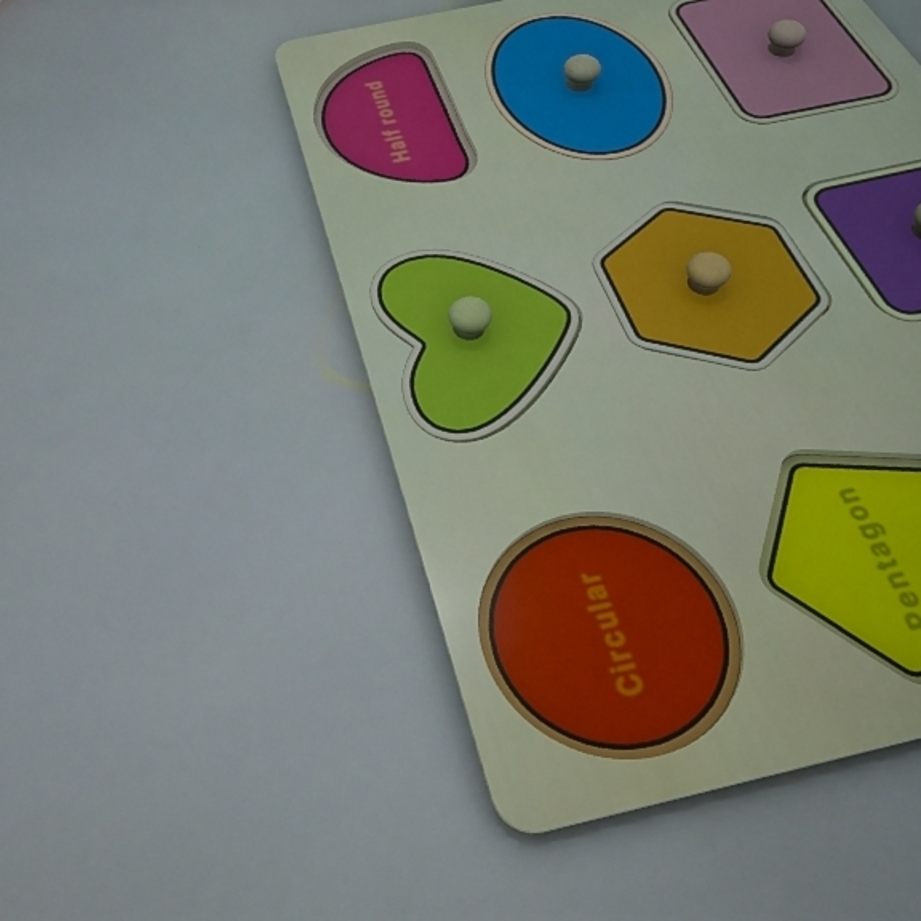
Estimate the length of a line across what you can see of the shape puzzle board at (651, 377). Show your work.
Real span ≈ 16.2 cm
Edge pixels: (387, 443), (893, 317)
Span in the image = √((893 − 387)² + (443 − 317)²) = 521 px
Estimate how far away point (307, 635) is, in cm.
25.1
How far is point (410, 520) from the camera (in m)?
0.263
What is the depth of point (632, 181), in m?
0.326
